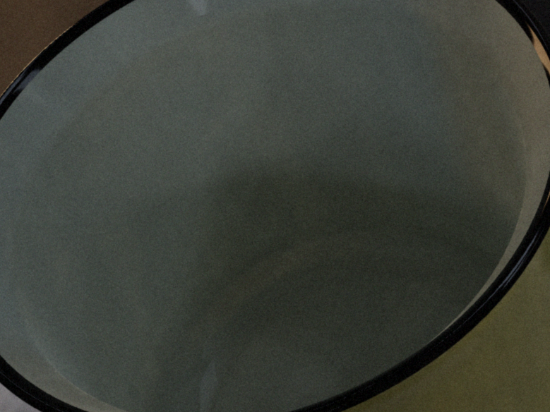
The spot at pixel (264, 398) has a depth from the camera of 0.252 m.
Measured from the camera, the yellow cup near (337, 307) is 0.261 m away.
From where the picture was taken, the spot at pixel (134, 381) is about 0.242 m away.
